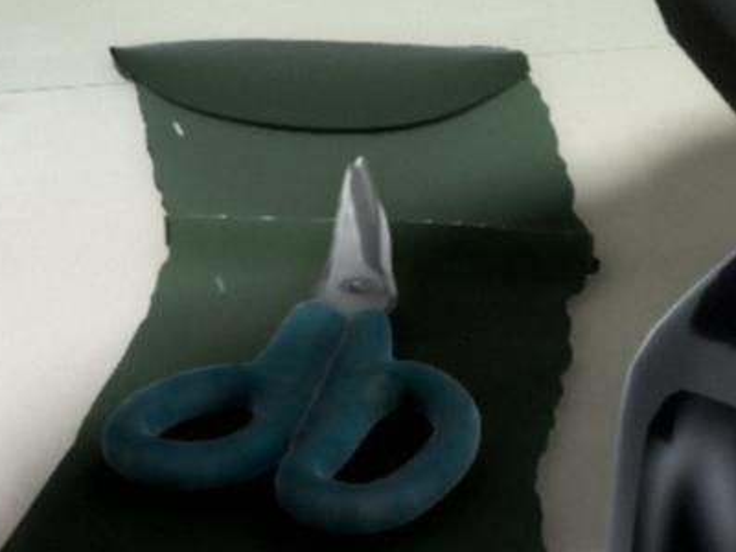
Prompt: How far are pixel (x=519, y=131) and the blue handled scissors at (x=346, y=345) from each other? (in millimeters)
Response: 178 millimetres.

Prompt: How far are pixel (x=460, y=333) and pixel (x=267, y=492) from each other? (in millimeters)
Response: 96 millimetres.

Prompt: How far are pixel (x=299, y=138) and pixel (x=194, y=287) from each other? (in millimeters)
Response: 108 millimetres.

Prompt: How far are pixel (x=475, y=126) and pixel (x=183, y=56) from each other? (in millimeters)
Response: 100 millimetres.

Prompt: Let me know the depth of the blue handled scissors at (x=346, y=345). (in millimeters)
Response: 767 millimetres.

